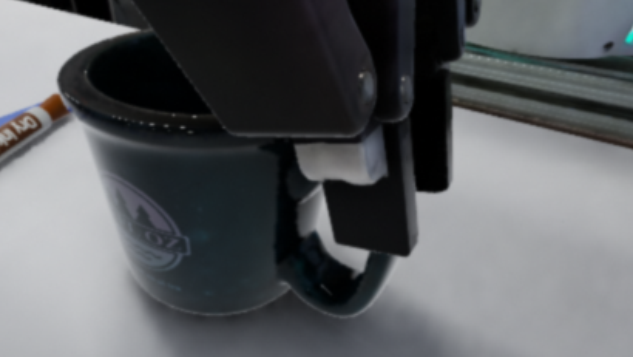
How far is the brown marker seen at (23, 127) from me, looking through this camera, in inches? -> 8.5 inches
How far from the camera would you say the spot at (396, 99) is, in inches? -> 2.8 inches
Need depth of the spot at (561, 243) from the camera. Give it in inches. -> 8.6 inches
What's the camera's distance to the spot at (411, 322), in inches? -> 6.3 inches
